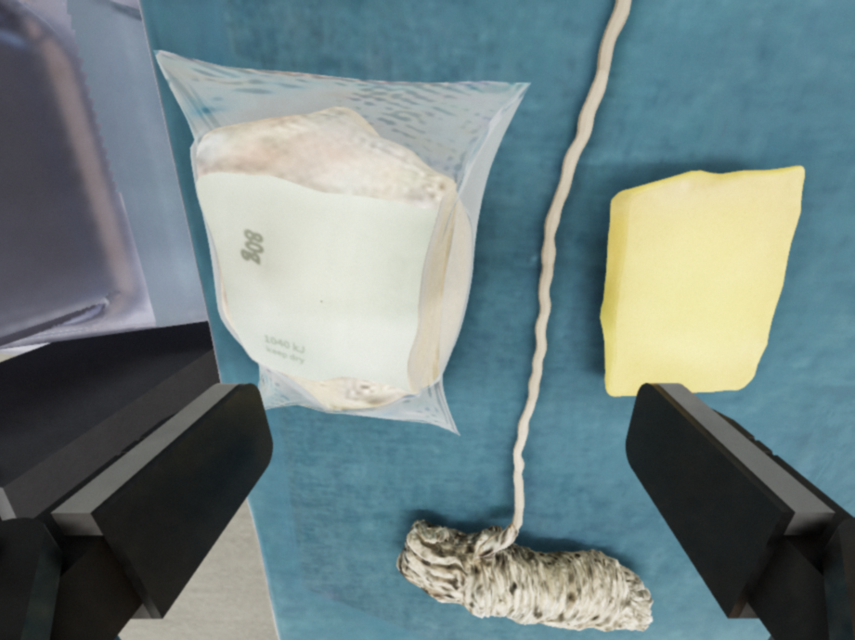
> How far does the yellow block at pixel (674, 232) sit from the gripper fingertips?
around 11.3 centimetres
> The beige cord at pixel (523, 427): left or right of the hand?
right
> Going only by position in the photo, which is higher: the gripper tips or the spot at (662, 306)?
the spot at (662, 306)
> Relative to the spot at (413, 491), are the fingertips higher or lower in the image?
higher
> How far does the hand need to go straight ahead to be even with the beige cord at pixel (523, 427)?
around 9.1 centimetres
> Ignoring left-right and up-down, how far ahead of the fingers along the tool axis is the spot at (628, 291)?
around 6.7 centimetres
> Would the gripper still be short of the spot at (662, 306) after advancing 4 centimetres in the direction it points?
yep
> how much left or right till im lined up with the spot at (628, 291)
right by 7.2 centimetres
